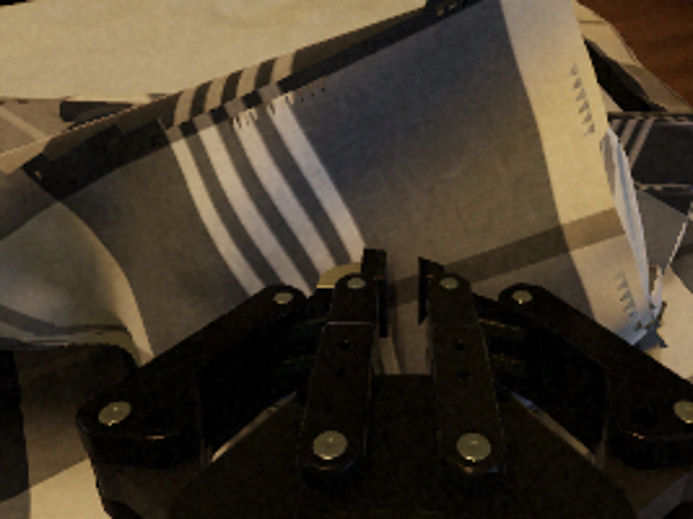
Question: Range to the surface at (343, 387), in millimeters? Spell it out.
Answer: one hundred twenty-three millimetres

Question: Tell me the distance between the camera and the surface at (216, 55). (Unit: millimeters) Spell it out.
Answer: six hundred sixty-seven millimetres

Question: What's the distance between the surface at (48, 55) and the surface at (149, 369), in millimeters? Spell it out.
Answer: six hundred seventy-eight millimetres

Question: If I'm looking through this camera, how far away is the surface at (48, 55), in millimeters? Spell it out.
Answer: six hundred ninety-three millimetres

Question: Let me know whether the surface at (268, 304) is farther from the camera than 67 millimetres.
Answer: yes

